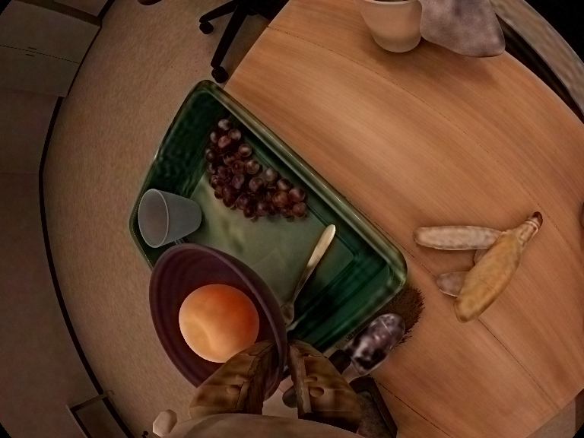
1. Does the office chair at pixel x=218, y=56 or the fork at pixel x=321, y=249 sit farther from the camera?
the office chair
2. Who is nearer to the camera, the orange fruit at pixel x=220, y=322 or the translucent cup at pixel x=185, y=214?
the orange fruit
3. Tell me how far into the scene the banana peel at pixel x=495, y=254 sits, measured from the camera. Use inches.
7.0 inches
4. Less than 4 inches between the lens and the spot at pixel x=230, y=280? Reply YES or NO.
NO
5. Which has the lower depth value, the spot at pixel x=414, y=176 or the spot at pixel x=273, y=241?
the spot at pixel x=414, y=176
